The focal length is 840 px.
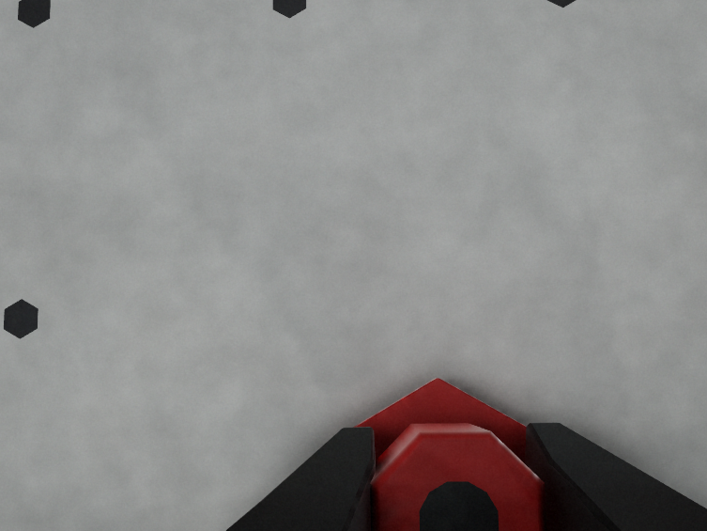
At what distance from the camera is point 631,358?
115 mm

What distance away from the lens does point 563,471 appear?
86 mm

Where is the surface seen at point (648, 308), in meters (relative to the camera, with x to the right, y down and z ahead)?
(0.040, 0.006, 0.116)

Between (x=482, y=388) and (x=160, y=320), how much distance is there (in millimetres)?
46

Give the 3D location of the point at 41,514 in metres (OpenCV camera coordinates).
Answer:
(-0.043, 0.035, 0.114)

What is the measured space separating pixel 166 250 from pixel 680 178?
0.073 meters

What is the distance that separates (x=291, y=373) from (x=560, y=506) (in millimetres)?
43

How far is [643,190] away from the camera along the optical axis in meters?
0.119

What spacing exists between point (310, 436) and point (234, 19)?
62 mm

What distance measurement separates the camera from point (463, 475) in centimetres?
8.6

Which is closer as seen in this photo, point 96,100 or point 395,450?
point 395,450

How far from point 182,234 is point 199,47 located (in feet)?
0.093

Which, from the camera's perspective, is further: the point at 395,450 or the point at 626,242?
the point at 626,242

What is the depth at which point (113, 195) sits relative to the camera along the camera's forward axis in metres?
0.121

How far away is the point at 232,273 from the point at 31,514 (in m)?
0.043

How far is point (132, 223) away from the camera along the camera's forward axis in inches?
4.73

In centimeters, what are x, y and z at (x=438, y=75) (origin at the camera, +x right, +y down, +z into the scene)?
(1.2, -2.8, 12.2)

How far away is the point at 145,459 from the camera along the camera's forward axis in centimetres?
11.5

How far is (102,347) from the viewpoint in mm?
118

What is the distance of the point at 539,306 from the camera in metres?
0.117
